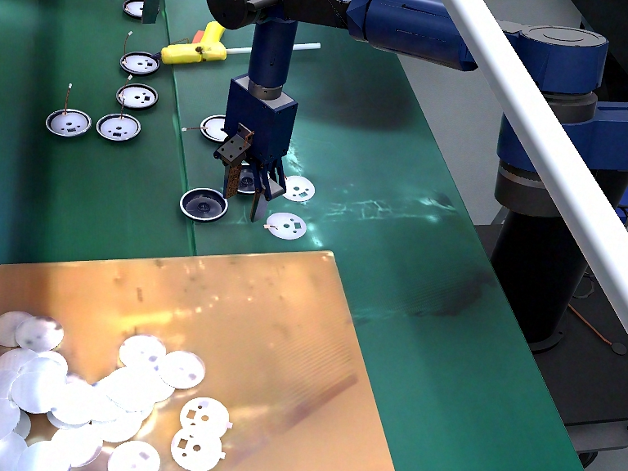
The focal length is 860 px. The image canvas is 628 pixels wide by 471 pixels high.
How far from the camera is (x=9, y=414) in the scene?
90.6 cm

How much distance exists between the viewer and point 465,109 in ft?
9.14

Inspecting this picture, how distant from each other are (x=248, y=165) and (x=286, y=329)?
0.31m

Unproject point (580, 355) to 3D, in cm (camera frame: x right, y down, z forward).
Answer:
(48.6, 21.9, 157.2)

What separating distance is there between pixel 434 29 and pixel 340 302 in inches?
17.04

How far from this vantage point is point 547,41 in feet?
2.32

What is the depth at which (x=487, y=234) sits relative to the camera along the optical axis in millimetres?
1777

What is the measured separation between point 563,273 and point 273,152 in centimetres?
60.9

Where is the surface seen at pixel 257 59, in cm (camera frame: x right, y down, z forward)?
(-6.6, -20.6, 100.9)

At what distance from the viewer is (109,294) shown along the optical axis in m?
1.06

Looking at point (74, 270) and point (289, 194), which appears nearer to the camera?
point (74, 270)

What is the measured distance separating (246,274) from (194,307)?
0.09 m

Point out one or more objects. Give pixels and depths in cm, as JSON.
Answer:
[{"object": "brown wooden board", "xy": [258, 325], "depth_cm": 105.9}, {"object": "white disc", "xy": [154, 347], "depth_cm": 101.0}, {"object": "yellow glue gun", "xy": [216, 30], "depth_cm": 149.9}, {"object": "wired disc", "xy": [276, 226], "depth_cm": 115.6}]

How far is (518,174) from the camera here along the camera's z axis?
2.482 ft

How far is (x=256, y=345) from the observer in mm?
1036

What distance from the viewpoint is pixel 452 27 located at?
0.76 meters

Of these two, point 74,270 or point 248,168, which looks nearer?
point 74,270
